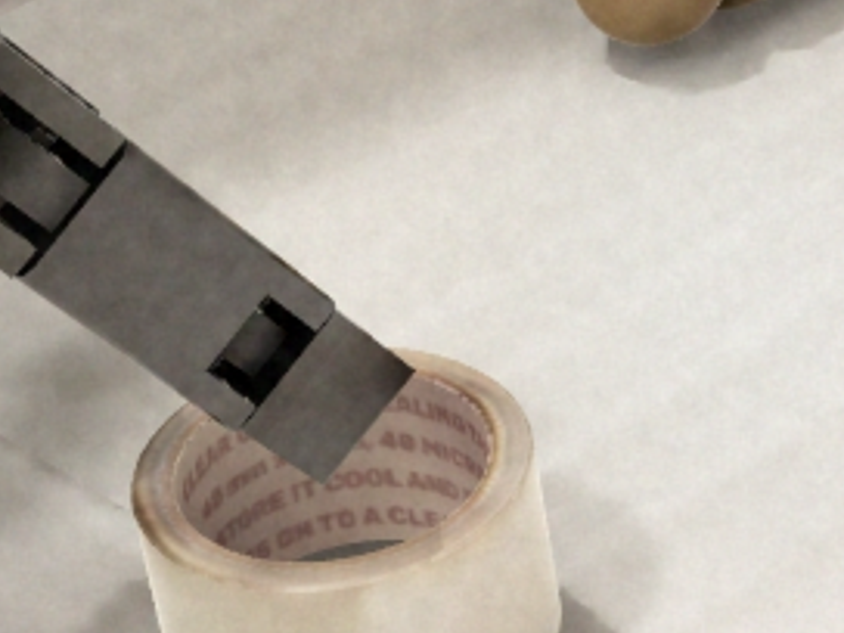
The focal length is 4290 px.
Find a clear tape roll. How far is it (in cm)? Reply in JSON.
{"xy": [224, 591], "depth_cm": 93.0}
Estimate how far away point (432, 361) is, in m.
0.991
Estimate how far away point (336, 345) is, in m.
0.927
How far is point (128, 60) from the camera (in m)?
1.230
